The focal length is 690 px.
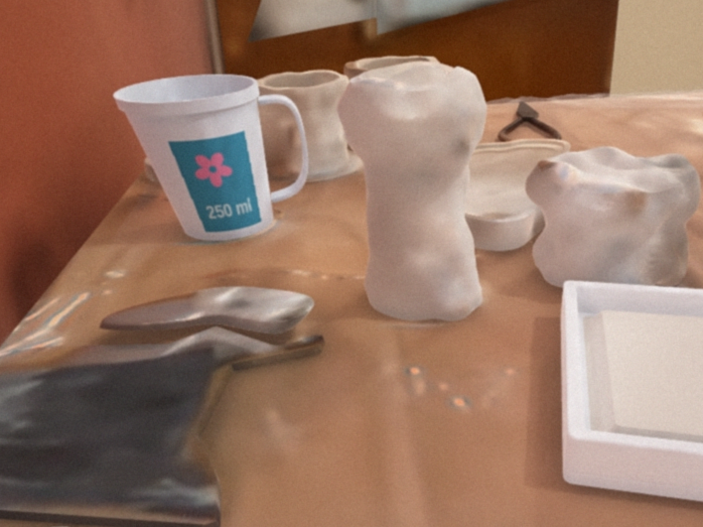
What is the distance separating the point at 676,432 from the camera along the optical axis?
0.221m

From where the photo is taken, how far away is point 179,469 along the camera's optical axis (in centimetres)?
23.2

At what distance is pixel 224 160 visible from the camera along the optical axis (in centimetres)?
40.3

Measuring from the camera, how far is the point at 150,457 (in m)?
0.239

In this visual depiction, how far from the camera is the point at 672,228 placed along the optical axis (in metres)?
0.329

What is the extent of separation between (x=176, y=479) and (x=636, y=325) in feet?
0.620

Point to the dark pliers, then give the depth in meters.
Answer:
(529,113), 0.649 meters

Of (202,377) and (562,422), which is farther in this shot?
(202,377)

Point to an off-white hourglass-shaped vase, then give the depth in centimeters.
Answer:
(426, 176), 29.7 centimeters

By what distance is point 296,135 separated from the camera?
20.12 inches

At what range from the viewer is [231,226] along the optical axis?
0.421m

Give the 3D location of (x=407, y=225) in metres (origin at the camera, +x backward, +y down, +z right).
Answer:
(-0.307, -0.017, 0.025)

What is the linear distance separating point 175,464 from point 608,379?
156mm

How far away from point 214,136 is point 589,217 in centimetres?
21.0

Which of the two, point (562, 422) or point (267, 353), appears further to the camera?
point (267, 353)

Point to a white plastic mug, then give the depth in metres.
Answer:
(192, 135), 0.391 metres

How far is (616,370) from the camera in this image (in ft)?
0.833

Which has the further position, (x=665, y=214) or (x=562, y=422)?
(x=665, y=214)

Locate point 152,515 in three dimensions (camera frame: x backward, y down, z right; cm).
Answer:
(-21.4, 7.8, -6.1)

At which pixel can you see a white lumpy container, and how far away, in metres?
[621,199], 0.308 metres

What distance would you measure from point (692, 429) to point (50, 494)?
0.686 ft
